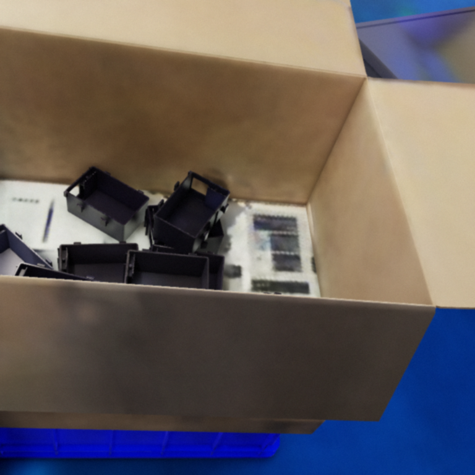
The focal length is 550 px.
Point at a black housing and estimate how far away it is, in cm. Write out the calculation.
Position in the image: (187, 206)
Opposite edges: (170, 246), (207, 179)
Size in pixels = √((207 - 170)² + (246 - 179)²) = 77 px
Real size ≈ 13.6 cm
Distance from the camera = focal length × real size / size in pixels = 550 × 13.6 / 77 = 97.1 cm
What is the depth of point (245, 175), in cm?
103.4
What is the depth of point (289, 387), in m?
0.668
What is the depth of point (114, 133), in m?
0.928
